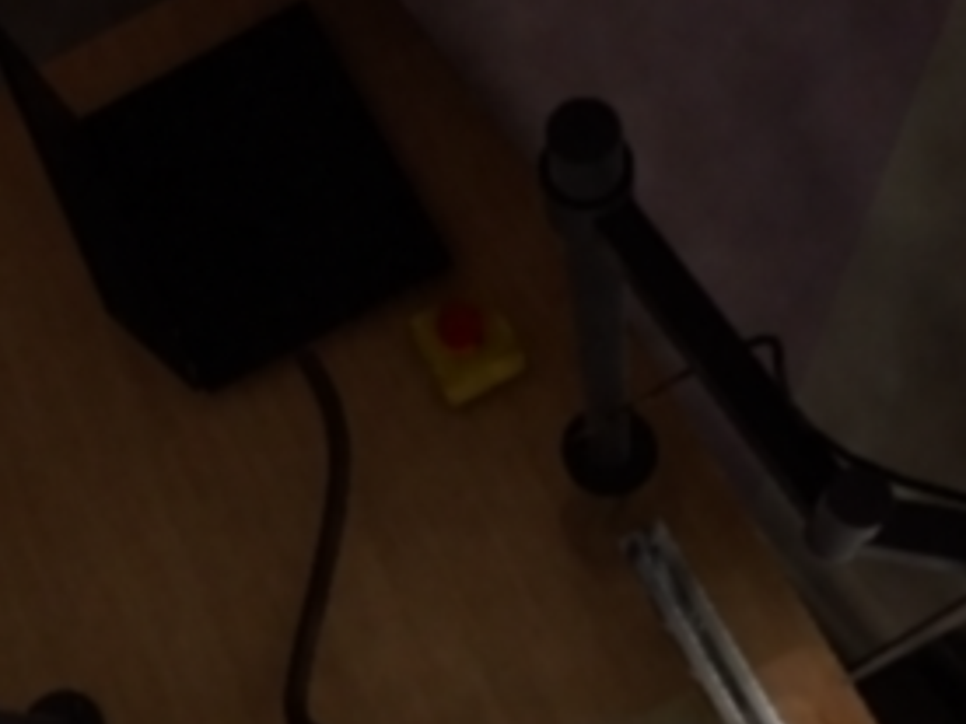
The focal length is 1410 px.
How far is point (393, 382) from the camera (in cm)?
118.8
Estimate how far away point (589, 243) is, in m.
0.652
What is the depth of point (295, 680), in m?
1.102
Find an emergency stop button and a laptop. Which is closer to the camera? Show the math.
Emergency stop button: at (470, 334), depth ≈ 110.4 cm
Laptop: at (267, 271), depth ≈ 122.4 cm
Depths: 110.4 < 122.4
Closer to the camera: emergency stop button
